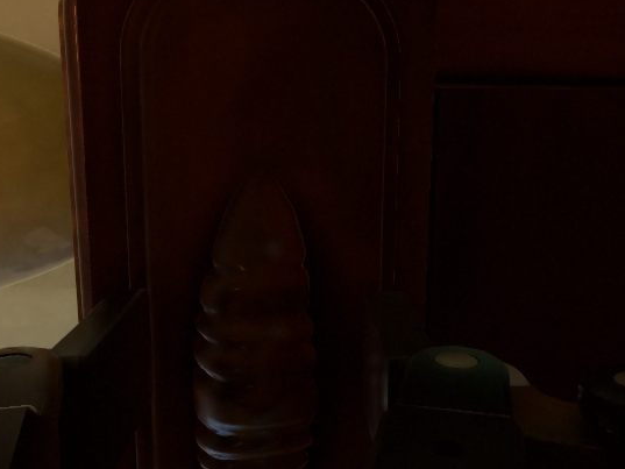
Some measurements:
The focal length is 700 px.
Along the camera's viewing axis, point (363,42) is 14 centimeters out.
Seen from the camera, point (449,376) lies at a depth of 8 centimeters.
The distance from the camera to point (103,343) is 10 centimeters.
